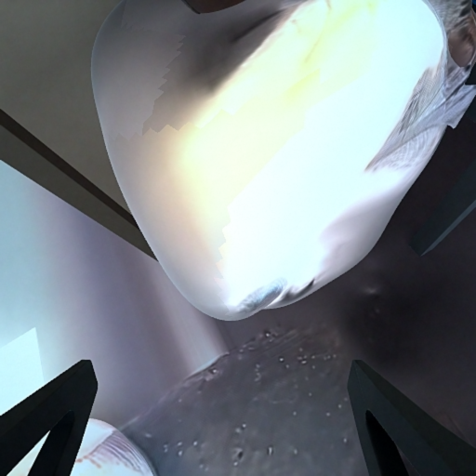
Is the closest approach of the TCP's axis to the point at (321, 121) within 4 cm?
1) Yes
2) No
=> 2)
Fingertips to the point at (392, 10): how far?
1) 8.9 cm
2) 29.8 cm
3) 54.7 cm
4) 16.2 cm
=> 2)
Along the tool's pointing axis, how far past the tip is the point at (321, 121)?
1) 7.6 cm
2) 4.8 cm
3) 12.0 cm
4) 18.8 cm
=> 4)
Relative to the gripper, where exactly is the point at (281, 37): left/right, above/below, ahead/behind?
1) 4.0 cm left; 13.1 cm down; 20.9 cm forward
2) 4.0 cm right; 13.1 cm down; 20.9 cm forward
3) 4.0 cm left; 13.1 cm up; 20.9 cm forward
4) 4.0 cm right; 13.1 cm up; 20.9 cm forward
=> 4)
